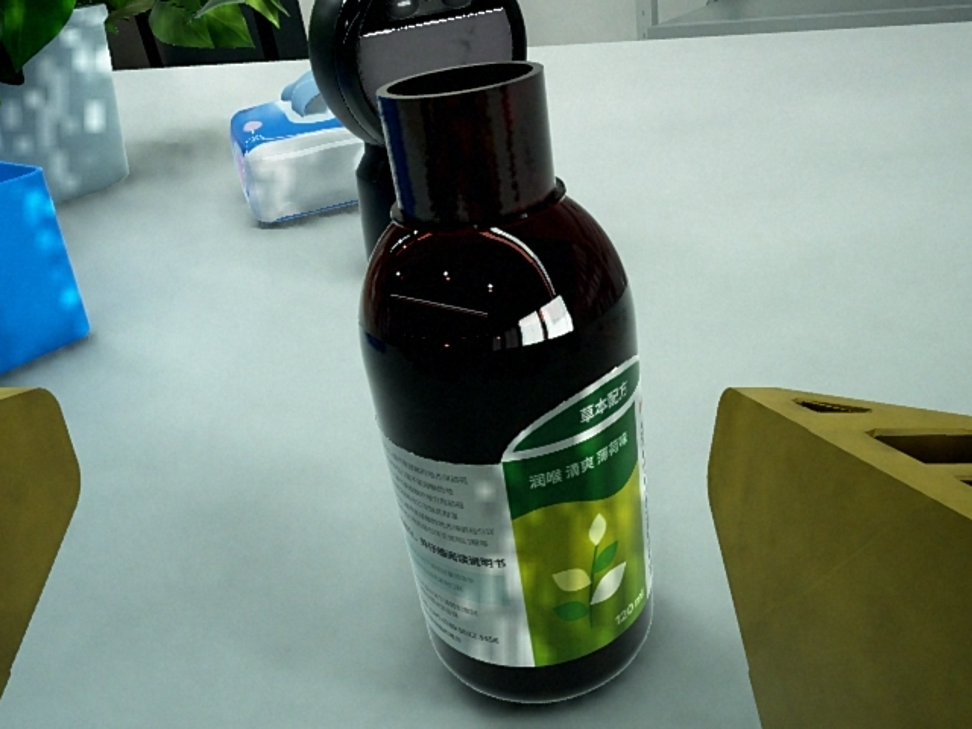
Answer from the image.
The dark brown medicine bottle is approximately 4.5 cm in width.
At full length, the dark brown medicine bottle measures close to 11.4 cm.
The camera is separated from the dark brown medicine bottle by 14.1 cm.
